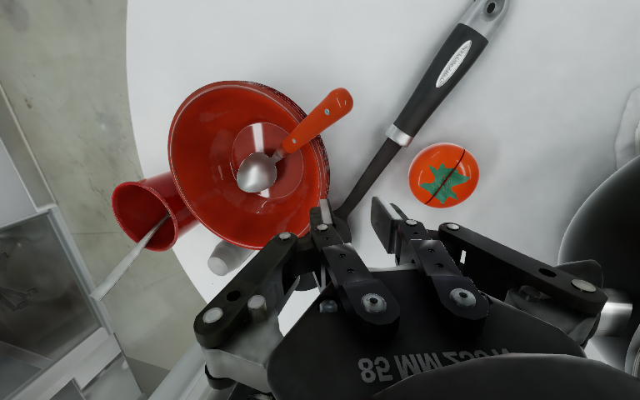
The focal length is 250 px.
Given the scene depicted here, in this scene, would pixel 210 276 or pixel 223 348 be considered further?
pixel 210 276

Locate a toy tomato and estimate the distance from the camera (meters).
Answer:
(465, 182), 0.214 meters

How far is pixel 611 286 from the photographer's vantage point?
164mm

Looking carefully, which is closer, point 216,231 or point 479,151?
point 479,151

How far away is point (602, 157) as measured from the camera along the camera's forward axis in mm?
216

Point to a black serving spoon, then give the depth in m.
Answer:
(442,65), 0.199 m

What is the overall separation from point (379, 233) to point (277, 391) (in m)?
0.108

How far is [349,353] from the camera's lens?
0.214ft

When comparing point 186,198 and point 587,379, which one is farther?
point 186,198

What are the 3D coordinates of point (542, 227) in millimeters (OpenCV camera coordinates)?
(221, 27, 249)

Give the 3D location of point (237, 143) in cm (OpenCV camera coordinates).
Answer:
(-9.2, -6.3, 28.1)

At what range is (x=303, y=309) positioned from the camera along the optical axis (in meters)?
0.384

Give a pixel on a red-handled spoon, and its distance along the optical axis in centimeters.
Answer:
[258, 175], 28.8 centimeters

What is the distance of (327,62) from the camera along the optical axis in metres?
0.244

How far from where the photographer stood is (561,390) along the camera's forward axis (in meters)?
0.032

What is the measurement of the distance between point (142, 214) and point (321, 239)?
307 mm

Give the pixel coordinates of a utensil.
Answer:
[126,261]

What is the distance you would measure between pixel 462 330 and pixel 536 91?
239 millimetres

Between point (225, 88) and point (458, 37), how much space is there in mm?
188

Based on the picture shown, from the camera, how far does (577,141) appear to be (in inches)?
8.50

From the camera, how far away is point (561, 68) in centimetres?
20.1
